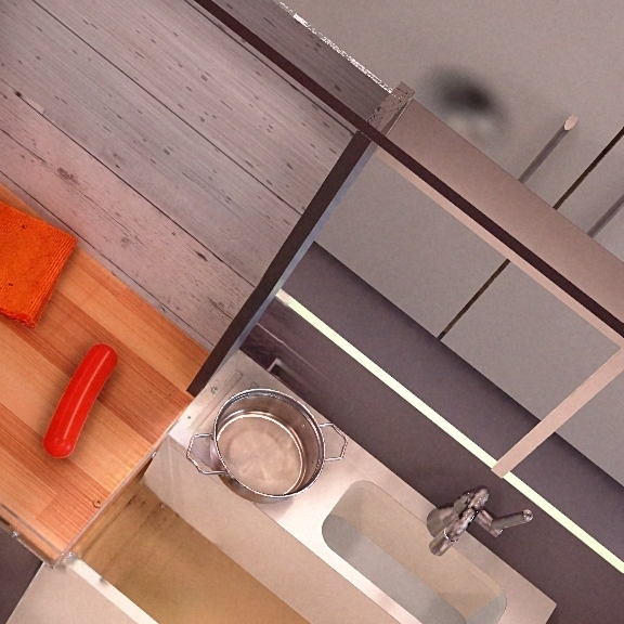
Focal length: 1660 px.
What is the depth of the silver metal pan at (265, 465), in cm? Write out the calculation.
True span ~ 9.7 cm
Opposite edges: (222, 406), (308, 487)
Span in pixels = sqrt((308 - 222)**2 + (487 - 406)**2) = 118 px
Distance from the camera = focal length * true span / span in pixels = 1660 * 9.7 / 118 = 136.5 cm
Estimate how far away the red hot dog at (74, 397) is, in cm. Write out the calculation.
True span ~ 2.6 cm
Opposite edges: (64, 392), (92, 406)
Span in pixels = sqrt((92 - 64)**2 + (406 - 392)**2) = 31 px
Distance from the camera = focal length * true span / span in pixels = 1660 * 2.6 / 31 = 139.2 cm
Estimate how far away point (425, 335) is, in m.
2.18
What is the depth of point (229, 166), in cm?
126.8
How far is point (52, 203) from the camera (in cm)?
143.5
